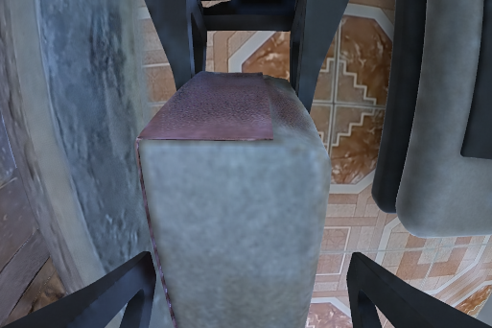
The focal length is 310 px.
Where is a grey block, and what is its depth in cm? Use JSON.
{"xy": [257, 137], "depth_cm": 6.5}
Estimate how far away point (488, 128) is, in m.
0.266
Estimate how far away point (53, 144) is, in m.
0.250
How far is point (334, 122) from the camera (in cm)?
47.0
